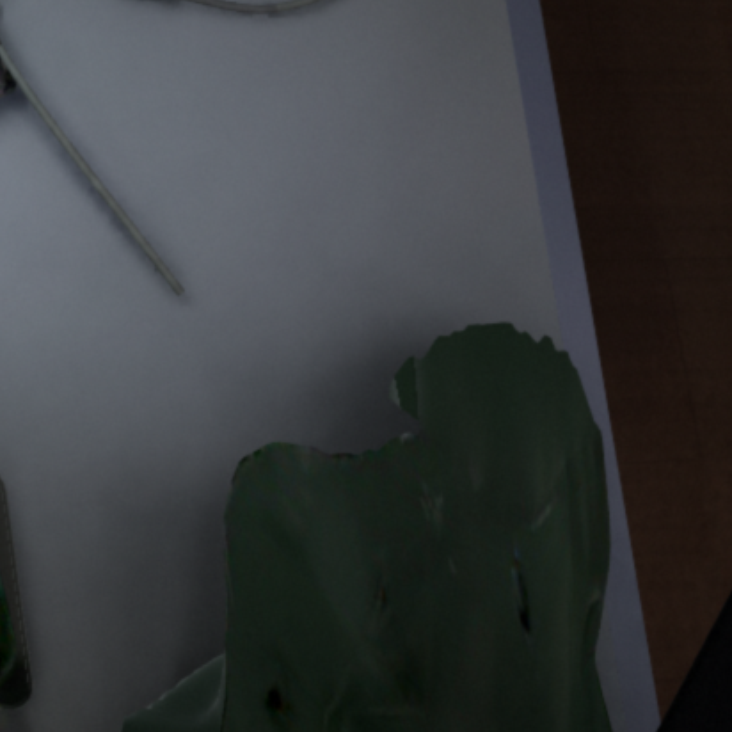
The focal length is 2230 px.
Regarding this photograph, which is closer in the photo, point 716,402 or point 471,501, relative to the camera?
point 471,501

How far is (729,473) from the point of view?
204.4 cm

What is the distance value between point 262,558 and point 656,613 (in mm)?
1045

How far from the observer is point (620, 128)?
7.065 feet

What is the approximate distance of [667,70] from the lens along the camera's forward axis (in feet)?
7.186

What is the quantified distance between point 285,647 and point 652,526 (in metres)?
1.076

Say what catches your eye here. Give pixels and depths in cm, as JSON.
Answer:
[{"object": "clear shallow tray", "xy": [16, 677], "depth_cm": 106.2}]

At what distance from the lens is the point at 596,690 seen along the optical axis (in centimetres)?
108.4

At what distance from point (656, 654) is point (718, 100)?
0.570 m

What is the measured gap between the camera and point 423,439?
1037 mm

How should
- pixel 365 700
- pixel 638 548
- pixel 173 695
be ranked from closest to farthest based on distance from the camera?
pixel 365 700 < pixel 173 695 < pixel 638 548

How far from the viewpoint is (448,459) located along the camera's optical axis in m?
1.040

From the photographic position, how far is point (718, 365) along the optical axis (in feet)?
6.833

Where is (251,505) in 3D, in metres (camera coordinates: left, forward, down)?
(0.051, 0.994, 0.062)

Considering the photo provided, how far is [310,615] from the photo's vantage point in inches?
38.53

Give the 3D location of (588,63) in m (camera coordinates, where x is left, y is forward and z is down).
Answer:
(-0.217, 2.173, -0.295)

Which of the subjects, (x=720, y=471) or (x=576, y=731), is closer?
(x=576, y=731)

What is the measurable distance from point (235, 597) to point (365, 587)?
0.058 meters
